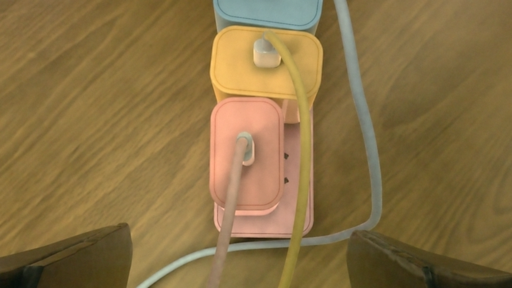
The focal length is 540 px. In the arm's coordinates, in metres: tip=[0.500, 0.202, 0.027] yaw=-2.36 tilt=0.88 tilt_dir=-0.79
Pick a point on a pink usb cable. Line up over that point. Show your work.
Pink usb cable: at (237, 173)
Spot straight below the gripper: (249, 230)
Error right in the picture: about -0.003 m
Error up in the picture: about 0.014 m
Picture right, in the arm's axes = (cos(yaw), sin(yaw)) = (cos(-2.36), sin(-2.36)) = (-0.710, -0.704)
Picture up, in the arm's axes = (-sin(yaw), cos(yaw)) = (0.704, -0.710)
Move = error right * picture right + error up * picture up = -0.003 * (-0.710, -0.704) + 0.014 * (0.704, -0.710) = (0.012, -0.008) m
Goal = tip + move = (0.500, 0.202) + (0.012, -0.008) = (0.512, 0.194) m
Distance to move = sqrt(0.012^2 + (-0.008)^2) = 0.014 m
Lined up already (within 0.02 m)? 0.014 < 0.02, so yes
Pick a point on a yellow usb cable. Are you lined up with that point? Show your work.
Yellow usb cable: at (305, 162)
Spot straight below the gripper: (249, 230)
Error right in the picture: about 0.017 m
Error up in the picture: about 0.017 m
Picture right, in the arm's axes = (cos(yaw), sin(yaw)) = (cos(-2.36), sin(-2.36)) = (-0.710, -0.704)
Picture up, in the arm's axes = (-sin(yaw), cos(yaw)) = (0.704, -0.710)
Move = error right * picture right + error up * picture up = 0.017 * (-0.710, -0.704) + 0.017 * (0.704, -0.710) = (0.000, -0.024) m
Goal = tip + move = (0.500, 0.202) + (0.000, -0.024) = (0.500, 0.178) m
Distance to move = sqrt(0.000^2 + (-0.024)^2) = 0.024 m
Lined up (within 0.02 m)? 0.024 >= 0.02, so no
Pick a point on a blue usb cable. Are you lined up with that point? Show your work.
Blue usb cable: at (353, 60)
Spot straight below the gripper: (249, 230)
Error right in the picture: about 0.030 m
Error up in the picture: about 0.044 m
Picture right, in the arm's axes = (cos(yaw), sin(yaw)) = (cos(-2.36), sin(-2.36)) = (-0.710, -0.704)
Picture up, in the arm's axes = (-sin(yaw), cos(yaw)) = (0.704, -0.710)
Move = error right * picture right + error up * picture up = 0.030 * (-0.710, -0.704) + 0.044 * (0.704, -0.710) = (0.010, -0.052) m
Goal = tip + move = (0.500, 0.202) + (0.010, -0.052) = (0.510, 0.150) m
Distance to move = sqrt(0.010^2 + (-0.052)^2) = 0.053 m
Lined up (within 0.02 m)? 0.053 >= 0.02, so no
